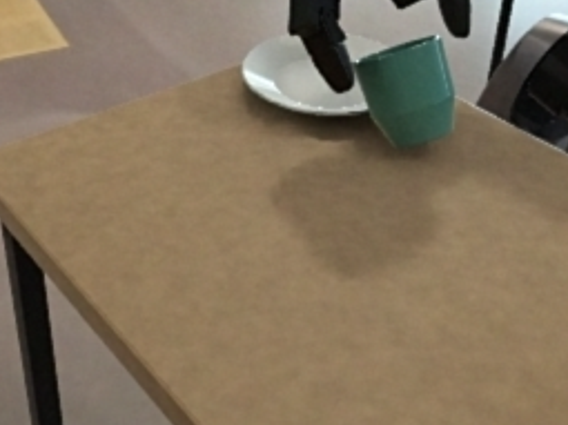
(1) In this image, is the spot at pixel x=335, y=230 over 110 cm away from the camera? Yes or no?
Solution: no
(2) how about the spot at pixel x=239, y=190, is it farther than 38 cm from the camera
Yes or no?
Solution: yes
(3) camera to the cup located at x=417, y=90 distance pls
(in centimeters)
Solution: 59.7 cm
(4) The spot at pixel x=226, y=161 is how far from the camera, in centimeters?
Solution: 61.9 cm
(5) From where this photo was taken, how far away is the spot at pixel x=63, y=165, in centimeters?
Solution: 60.5 cm
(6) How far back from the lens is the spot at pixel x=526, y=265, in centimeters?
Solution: 54.7 cm
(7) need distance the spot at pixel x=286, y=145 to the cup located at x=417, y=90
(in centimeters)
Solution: 10.2 cm
